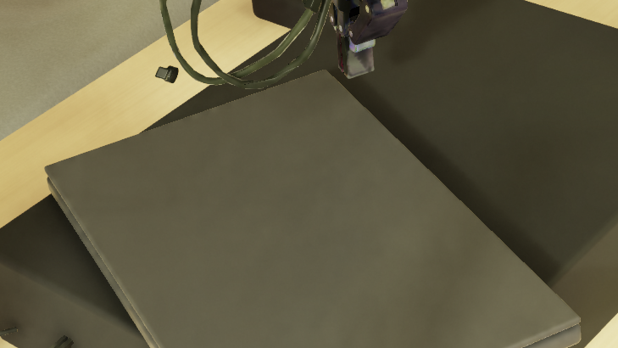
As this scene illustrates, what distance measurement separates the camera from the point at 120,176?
43.45 inches

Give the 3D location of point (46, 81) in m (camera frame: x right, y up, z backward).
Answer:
(-0.347, 0.121, -2.070)

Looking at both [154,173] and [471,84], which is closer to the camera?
[154,173]

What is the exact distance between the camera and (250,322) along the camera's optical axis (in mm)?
963

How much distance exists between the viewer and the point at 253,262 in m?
1.011

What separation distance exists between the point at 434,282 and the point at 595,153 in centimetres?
20.0

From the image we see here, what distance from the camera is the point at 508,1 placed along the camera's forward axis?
4.247 feet

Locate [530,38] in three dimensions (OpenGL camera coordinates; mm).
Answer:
(176, 107, -1244)

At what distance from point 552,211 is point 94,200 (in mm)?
313

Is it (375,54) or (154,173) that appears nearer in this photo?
(154,173)

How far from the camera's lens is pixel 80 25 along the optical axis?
218.2 cm

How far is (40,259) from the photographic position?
1.071 meters

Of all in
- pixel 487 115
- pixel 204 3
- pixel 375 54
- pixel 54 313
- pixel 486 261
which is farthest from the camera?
pixel 204 3

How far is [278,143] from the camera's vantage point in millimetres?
1118

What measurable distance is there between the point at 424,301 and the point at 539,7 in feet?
1.317

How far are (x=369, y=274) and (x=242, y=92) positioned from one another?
0.277 m

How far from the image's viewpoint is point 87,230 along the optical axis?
105.6 centimetres

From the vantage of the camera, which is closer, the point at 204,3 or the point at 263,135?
the point at 263,135

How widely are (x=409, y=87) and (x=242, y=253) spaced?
249 millimetres

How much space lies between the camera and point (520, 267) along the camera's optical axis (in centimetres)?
98.1

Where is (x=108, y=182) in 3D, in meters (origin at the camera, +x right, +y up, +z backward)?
(-0.141, -0.006, -1.099)

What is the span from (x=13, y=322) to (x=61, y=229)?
7.8cm

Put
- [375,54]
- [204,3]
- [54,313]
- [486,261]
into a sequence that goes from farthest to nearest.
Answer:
[204,3] > [375,54] > [54,313] > [486,261]
